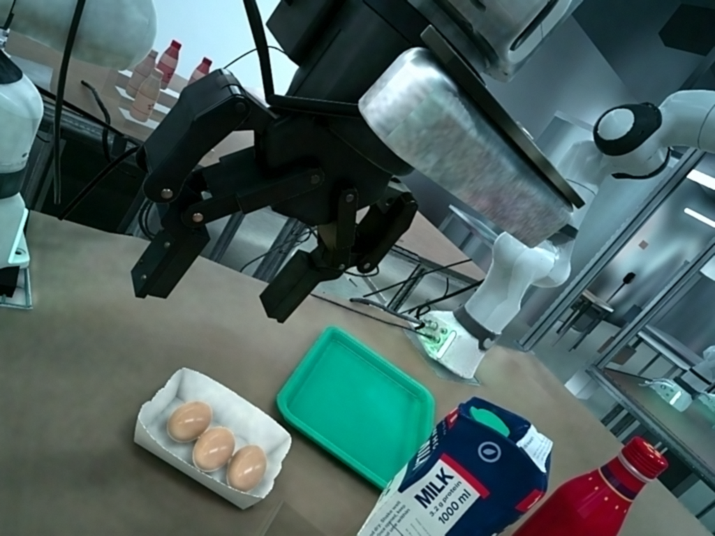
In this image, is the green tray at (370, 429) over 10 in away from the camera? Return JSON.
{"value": true}
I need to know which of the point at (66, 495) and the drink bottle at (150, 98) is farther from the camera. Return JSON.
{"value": "drink bottle at (150, 98)"}
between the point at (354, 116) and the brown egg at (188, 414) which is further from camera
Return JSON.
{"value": "brown egg at (188, 414)"}
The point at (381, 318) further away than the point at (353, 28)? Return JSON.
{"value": true}
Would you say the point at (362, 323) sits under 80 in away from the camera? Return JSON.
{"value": true}
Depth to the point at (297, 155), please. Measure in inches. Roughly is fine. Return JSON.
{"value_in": 8}
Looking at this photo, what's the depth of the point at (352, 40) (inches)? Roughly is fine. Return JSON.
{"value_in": 7}
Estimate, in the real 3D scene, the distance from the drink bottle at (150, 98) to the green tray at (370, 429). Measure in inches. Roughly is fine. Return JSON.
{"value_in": 43}
